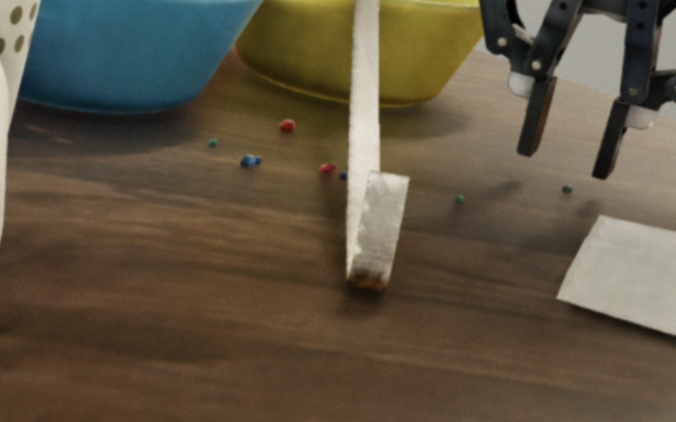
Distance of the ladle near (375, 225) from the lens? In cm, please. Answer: 39 cm
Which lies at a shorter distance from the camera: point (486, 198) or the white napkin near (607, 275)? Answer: the white napkin near (607, 275)
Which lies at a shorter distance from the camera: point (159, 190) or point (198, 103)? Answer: point (159, 190)
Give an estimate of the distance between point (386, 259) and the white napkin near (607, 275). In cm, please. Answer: 11 cm
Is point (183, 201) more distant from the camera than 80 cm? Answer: no
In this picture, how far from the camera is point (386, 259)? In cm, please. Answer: 39 cm
